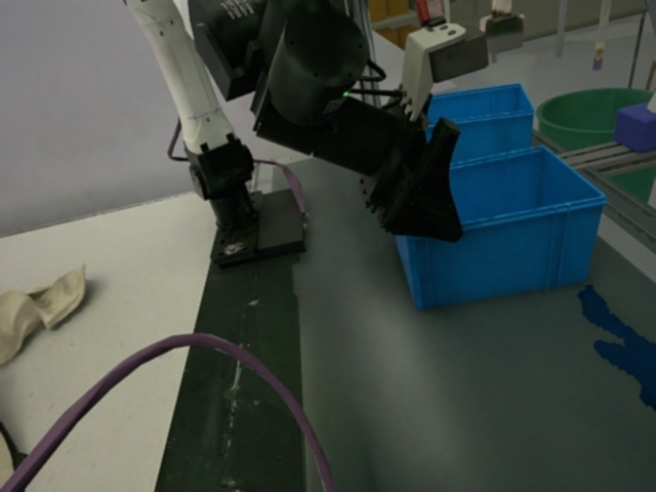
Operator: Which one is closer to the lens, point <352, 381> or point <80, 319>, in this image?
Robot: point <352, 381>
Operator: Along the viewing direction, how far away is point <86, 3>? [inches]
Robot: 30.4
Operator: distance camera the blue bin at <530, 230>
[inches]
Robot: 16.8
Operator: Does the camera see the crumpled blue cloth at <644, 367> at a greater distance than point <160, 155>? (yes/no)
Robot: no
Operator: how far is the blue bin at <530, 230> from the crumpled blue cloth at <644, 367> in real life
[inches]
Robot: 6.0
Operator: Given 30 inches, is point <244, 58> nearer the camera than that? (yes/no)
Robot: yes
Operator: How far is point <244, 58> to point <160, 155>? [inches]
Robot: 27.5
